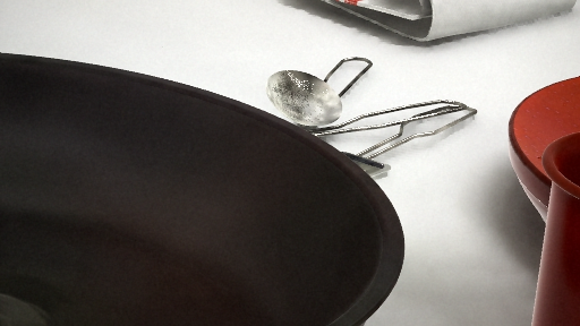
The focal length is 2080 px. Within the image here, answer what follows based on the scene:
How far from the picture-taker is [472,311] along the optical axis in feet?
2.703

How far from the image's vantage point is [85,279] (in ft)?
2.634

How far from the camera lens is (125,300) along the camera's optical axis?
2.588 feet

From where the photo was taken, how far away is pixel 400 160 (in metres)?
0.974

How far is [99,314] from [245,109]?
0.385ft

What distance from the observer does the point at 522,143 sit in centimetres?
90.9

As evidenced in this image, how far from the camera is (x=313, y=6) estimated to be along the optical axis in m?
1.192

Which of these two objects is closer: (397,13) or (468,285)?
(468,285)

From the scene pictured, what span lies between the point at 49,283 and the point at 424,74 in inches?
13.98

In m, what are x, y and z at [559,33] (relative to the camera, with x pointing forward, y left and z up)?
(1.191, -0.154, 0.074)

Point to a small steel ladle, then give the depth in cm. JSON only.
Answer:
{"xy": [322, 100], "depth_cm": 97.8}

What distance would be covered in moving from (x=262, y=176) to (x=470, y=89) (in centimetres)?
27.3

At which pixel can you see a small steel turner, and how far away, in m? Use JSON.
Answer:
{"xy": [367, 164], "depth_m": 0.956}

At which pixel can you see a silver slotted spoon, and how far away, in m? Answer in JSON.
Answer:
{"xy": [462, 106], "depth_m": 1.025}

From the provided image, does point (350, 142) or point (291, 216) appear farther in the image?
point (350, 142)

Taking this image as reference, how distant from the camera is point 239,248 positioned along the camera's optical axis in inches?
32.44

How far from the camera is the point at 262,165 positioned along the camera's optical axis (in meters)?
0.834

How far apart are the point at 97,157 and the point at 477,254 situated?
0.165m

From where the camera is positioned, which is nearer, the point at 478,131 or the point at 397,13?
the point at 478,131

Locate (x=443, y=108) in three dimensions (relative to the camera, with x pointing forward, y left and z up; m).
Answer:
(1.040, -0.077, 0.028)
